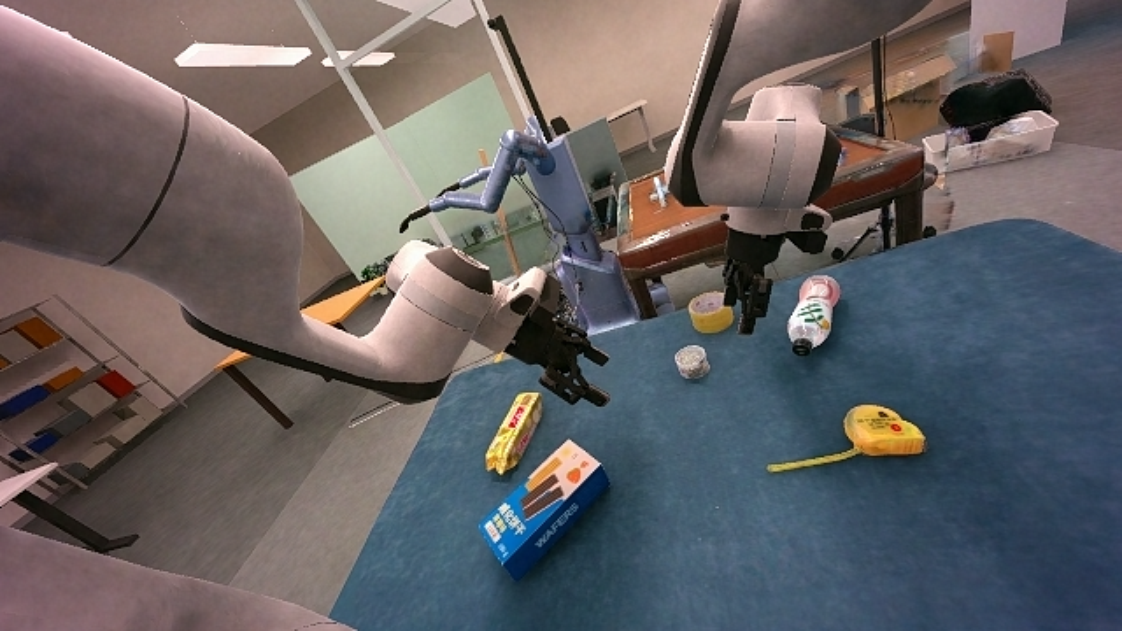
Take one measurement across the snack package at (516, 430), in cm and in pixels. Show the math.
Real size ≈ 19.1 cm
Opposite edges: (496, 471), (535, 392)
Apparent size = sqrt((535 - 496)^2 + (471 - 392)^2) = 88 px
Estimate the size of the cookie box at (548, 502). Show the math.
Real size ≈ 21.2 cm
Opposite edges: (496, 555), (594, 457)
Apparent size = sqrt((594 - 496)^2 + (555 - 457)^2) = 139 px
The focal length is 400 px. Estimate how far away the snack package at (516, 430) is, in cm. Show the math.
Distance from the camera = focal length * real size / apparent size = 400 * 19.1 / 88 = 86.8 cm
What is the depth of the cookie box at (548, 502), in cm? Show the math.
Distance from the camera = focal length * real size / apparent size = 400 * 21.2 / 139 = 61.0 cm
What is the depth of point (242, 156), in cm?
23.4
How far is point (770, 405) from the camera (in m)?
0.69
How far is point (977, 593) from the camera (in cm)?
40.3
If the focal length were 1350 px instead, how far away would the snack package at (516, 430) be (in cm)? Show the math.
Distance from the camera = focal length * real size / apparent size = 1350 * 19.1 / 88 = 293.0 cm
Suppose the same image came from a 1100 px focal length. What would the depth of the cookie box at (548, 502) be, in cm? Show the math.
Distance from the camera = focal length * real size / apparent size = 1100 * 21.2 / 139 = 167.8 cm
